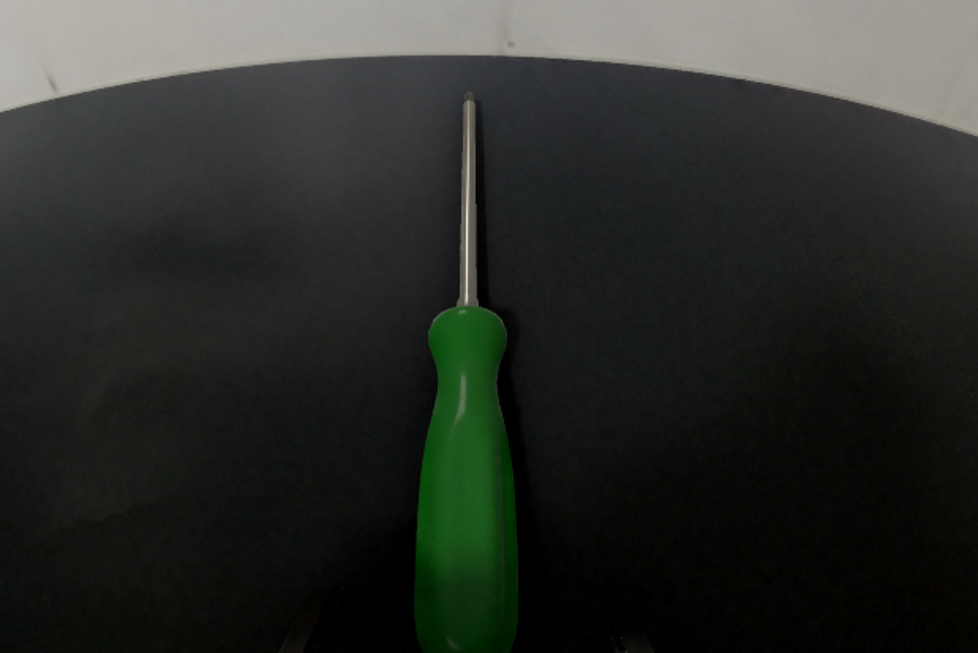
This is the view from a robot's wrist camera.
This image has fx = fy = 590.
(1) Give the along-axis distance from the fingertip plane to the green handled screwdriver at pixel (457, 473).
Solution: 0.025 m
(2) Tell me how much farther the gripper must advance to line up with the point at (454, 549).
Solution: 0.011 m
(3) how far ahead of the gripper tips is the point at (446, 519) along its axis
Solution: 0.016 m
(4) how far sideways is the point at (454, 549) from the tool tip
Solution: 0.003 m left
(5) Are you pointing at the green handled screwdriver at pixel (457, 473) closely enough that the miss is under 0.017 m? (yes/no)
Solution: No
